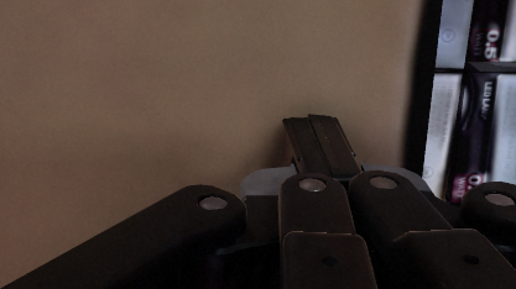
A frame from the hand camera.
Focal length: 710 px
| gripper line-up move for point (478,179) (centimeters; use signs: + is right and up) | +7.8, -4.7 |
